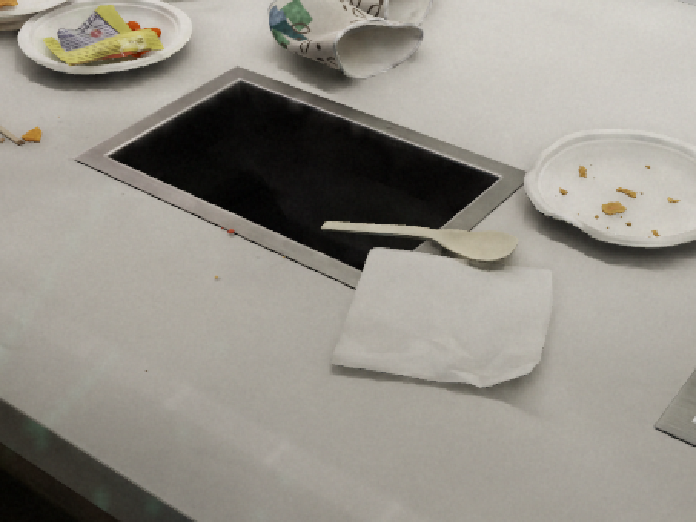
Prompt: is the camera less than 70in away from the white napkin located at <492, 303>
Response: Yes.

Prompt: Need depth of the surface at <241, 333> from the camera. Report lengths in inches. Digits only.
Response: 28.7

Prompt: Which of these is closer to the viewer: the surface at <195, 399> or the patterned paper cup located at <318, 14>?
Response: surface at <195, 399>

Prompt: How far away does the torn yellow wrapper located at <103, 43> sit from the point where this was shot? Report lengths in inches. Digits only.
Response: 40.0

